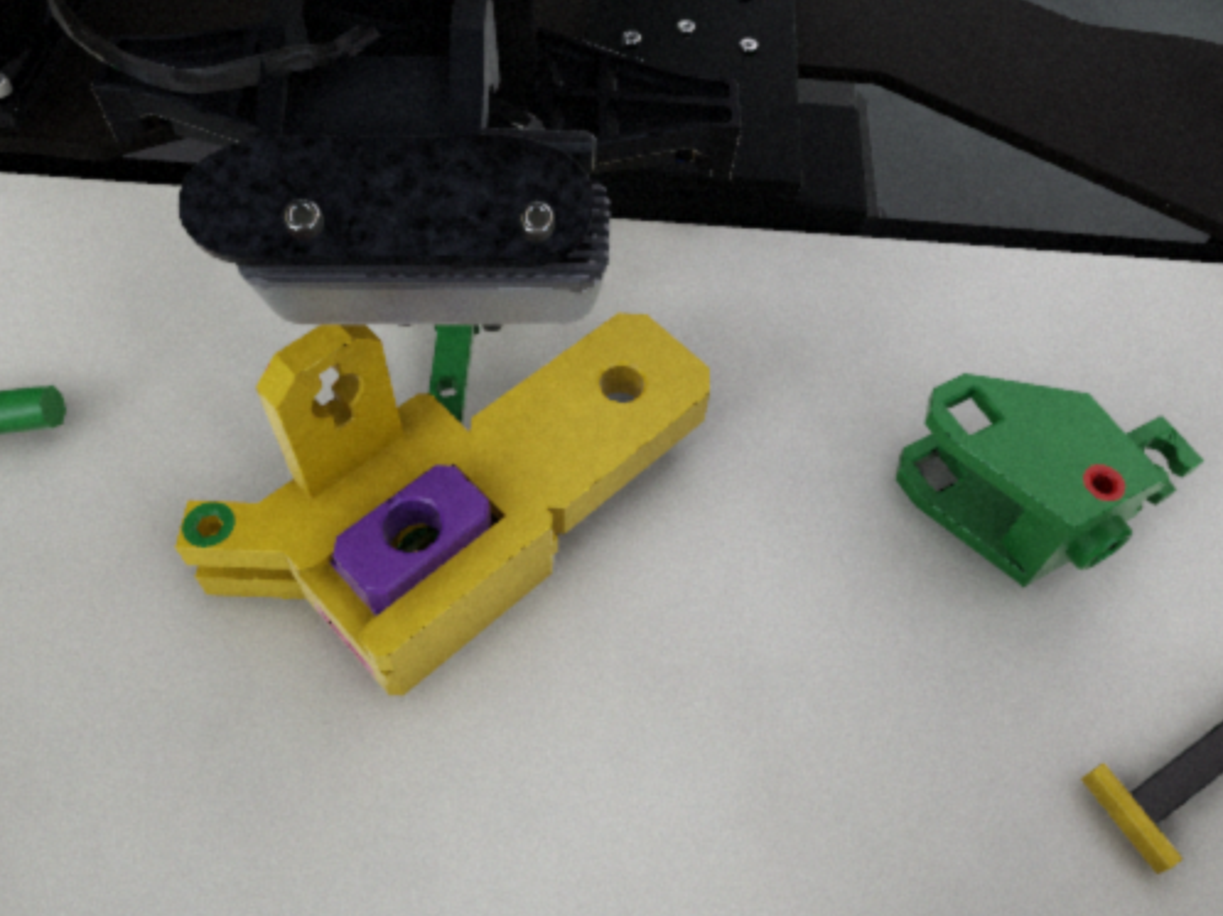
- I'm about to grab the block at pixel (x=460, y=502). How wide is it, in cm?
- About 2.5 cm
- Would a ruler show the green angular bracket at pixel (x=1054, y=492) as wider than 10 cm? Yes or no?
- No
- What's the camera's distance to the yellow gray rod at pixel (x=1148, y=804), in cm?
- About 32.1 cm
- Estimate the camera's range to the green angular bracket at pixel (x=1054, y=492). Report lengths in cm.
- About 33.6 cm
